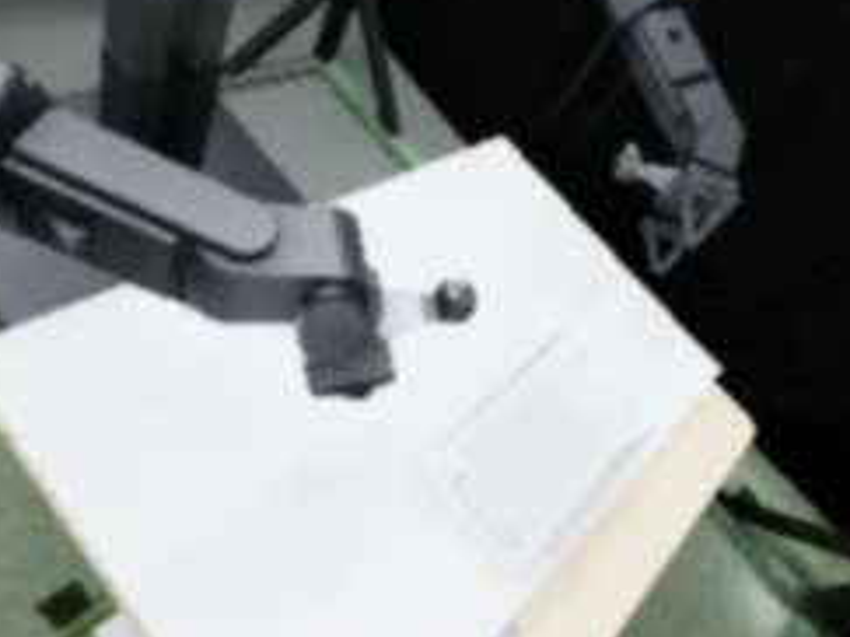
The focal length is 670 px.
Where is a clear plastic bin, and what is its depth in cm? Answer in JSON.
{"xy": [550, 418], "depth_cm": 81.2}
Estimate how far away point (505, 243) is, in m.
0.95
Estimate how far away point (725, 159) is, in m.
0.82
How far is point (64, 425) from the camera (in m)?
0.59
